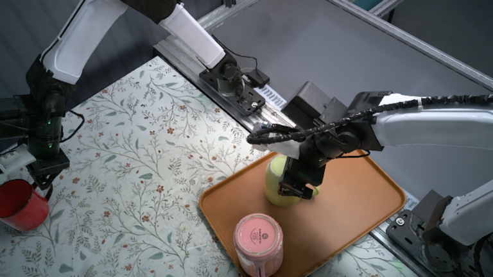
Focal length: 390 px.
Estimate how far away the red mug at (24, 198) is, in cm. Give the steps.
Real span ~ 11.0 cm
Edge pixels: (21, 230), (27, 181)
Span in the image = sqrt((27 - 21)**2 + (230 - 181)**2) = 49 px
Distance from the camera = focal length * real span / span in the image = 390 * 11.0 / 49 = 87.6 cm
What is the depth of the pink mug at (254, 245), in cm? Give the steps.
Real span ~ 8.4 cm
Edge pixels: (234, 245), (282, 245)
Span in the image = 282 - 234 = 48 px
Distance from the camera = focal length * real span / span in the image = 390 * 8.4 / 48 = 68.2 cm
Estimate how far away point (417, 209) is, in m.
0.808
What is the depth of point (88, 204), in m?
0.893
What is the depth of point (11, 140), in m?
1.059
